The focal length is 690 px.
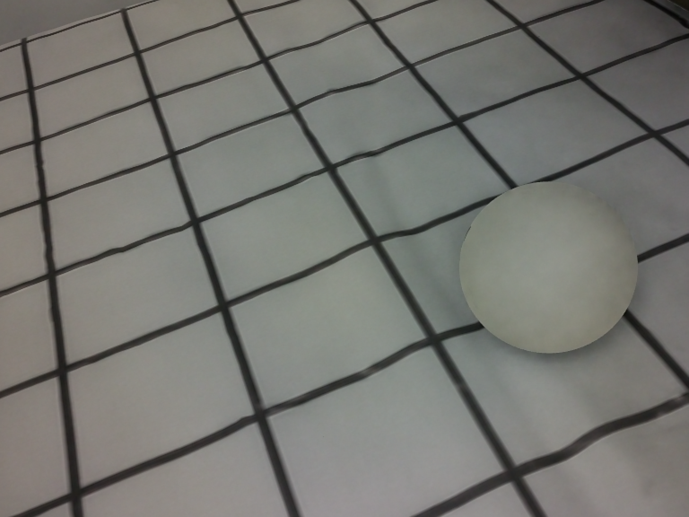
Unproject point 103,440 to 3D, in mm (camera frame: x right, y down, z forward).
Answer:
(-62, 46, 177)

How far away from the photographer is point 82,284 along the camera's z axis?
216mm

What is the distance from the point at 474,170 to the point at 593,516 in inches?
4.43

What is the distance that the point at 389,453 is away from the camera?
6.36 inches

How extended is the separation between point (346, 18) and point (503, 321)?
0.19 m

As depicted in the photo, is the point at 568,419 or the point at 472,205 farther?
the point at 472,205

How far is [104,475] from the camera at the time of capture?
0.17 metres

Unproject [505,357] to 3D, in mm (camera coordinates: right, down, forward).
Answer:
(40, 25, 173)

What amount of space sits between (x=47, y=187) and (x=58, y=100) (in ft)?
0.19

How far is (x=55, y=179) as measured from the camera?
0.835 feet

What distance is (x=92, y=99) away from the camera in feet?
0.94

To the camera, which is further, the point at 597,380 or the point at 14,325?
the point at 14,325

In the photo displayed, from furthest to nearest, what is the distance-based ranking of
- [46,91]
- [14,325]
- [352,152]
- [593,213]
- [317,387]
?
[46,91], [352,152], [14,325], [317,387], [593,213]

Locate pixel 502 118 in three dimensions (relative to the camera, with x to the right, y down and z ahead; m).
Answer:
(0.054, -0.048, 0.236)

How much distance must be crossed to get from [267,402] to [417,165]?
0.10 m

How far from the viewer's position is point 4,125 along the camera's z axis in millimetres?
285

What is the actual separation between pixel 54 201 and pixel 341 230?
0.11 meters

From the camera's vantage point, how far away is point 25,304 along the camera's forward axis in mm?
214

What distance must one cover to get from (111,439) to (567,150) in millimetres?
159

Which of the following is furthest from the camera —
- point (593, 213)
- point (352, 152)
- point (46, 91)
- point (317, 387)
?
point (46, 91)

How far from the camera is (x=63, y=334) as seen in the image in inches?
8.02

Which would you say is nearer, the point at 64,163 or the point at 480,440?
the point at 480,440

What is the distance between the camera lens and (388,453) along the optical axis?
0.530ft
